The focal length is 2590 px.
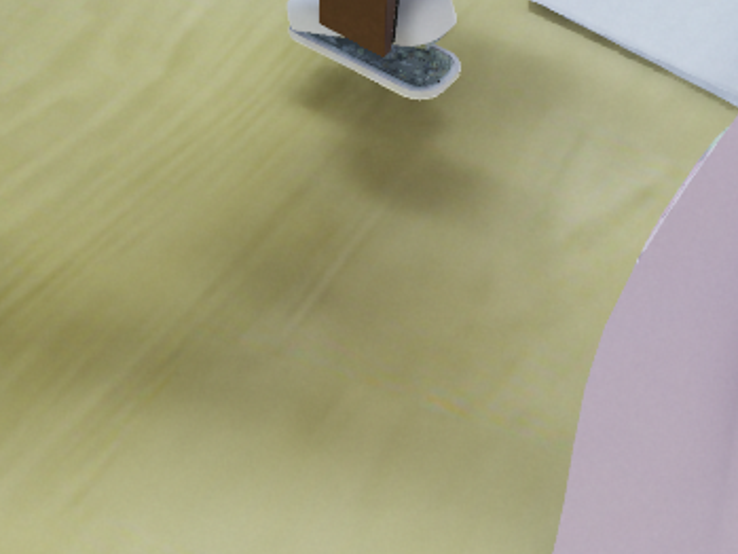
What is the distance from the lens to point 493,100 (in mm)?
899

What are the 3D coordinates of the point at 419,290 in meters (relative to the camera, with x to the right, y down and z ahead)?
(0.016, 0.004, 0.828)

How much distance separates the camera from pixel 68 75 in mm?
905

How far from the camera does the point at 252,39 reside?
3.024 feet

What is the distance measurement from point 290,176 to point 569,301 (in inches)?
4.22

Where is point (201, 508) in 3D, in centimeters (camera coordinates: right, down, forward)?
(-4.9, 6.8, 75.8)

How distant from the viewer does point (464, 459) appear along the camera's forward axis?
0.775 m

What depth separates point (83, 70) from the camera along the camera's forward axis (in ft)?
2.976

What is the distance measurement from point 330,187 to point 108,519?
6.36 inches

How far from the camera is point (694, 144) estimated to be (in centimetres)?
88.3

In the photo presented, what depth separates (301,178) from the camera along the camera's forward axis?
0.867 metres

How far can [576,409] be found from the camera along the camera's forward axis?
31.14 inches

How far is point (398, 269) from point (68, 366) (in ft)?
0.369

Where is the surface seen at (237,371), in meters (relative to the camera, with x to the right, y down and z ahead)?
(-0.040, 0.029, 0.800)

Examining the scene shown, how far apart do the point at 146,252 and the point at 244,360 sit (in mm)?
59

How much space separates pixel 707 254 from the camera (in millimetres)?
627
